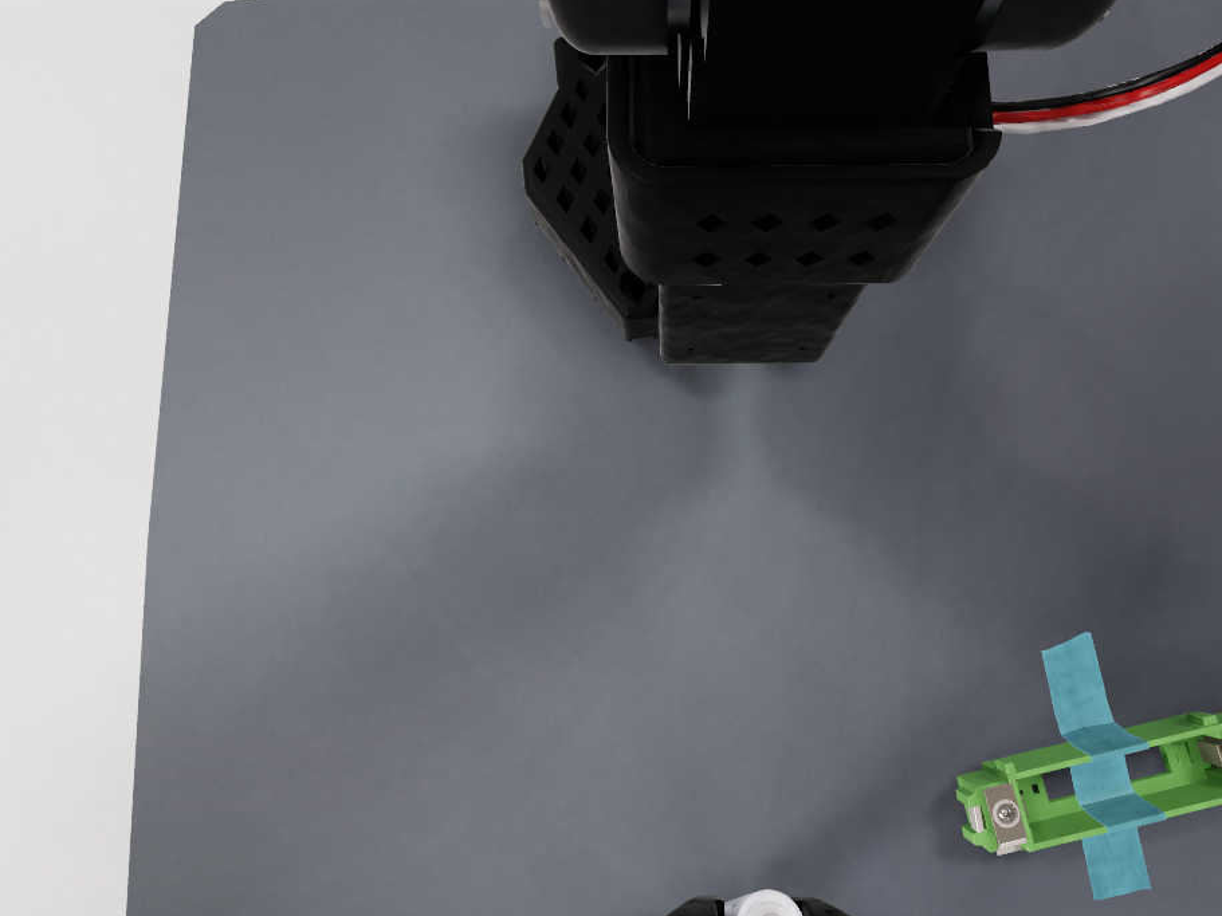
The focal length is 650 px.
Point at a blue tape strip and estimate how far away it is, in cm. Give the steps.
Position in the image: (1101, 801)
Edge pixels: (1082, 633), (1137, 890)
Size in the image = √((1137 − 1082)² + (890 − 633)²) = 263 px
Real size ≈ 7.0 cm
Depth = focal length × real size / size in the image = 650 × 7.0 / 263 = 17.3 cm
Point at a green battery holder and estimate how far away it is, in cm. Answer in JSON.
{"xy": [1193, 783], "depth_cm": 18.0}
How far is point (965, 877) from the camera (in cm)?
17.9
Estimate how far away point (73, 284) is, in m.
0.20
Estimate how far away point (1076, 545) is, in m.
0.19
